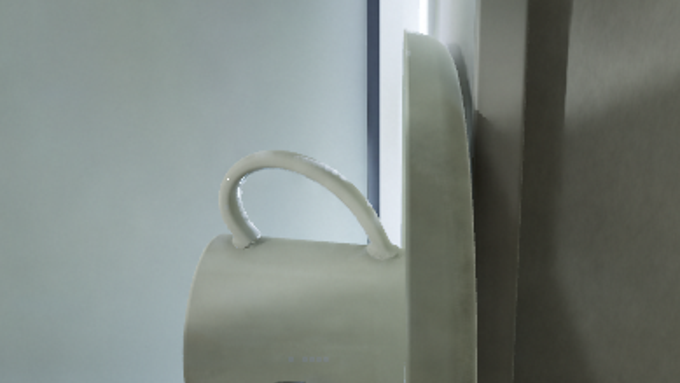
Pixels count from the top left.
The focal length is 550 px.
distance camera the spot at (x=651, y=305)
(Unit: millimeters) About 190 millimeters.
How far does the spot at (x=319, y=125) lie from the point of view of this shot in millimeters? About 557 millimeters.
I'd like the distance from the camera to the spot at (x=107, y=133). (Unit: millimeters) About 583 millimeters.
Please report the distance between the lens and the spot at (x=191, y=23). (Unit: millimeters) About 563 millimeters.
Can you tell how far the spot at (x=595, y=259) is from the camera in millimeters? About 191 millimeters.
Say whether the spot at (x=493, y=340) sits closer to the lens than the spot at (x=74, y=338) does. Yes.
how far away is the spot at (x=74, y=338) from the spot at (x=319, y=125)
(Unit: millimeters) About 345 millimeters.
